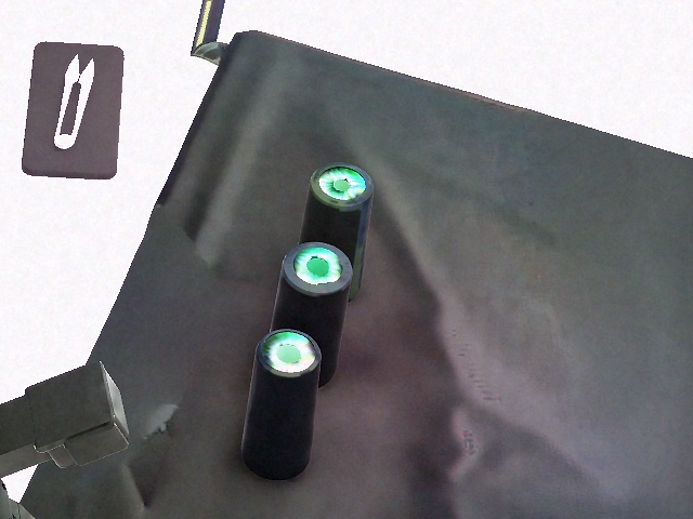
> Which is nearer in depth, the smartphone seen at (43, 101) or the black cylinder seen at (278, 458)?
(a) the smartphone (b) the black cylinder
(b) the black cylinder
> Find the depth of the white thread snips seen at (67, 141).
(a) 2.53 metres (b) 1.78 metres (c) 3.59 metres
(b) 1.78 metres
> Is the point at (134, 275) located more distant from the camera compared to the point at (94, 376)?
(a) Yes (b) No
(a) Yes
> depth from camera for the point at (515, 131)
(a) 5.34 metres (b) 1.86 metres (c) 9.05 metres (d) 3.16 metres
(b) 1.86 metres
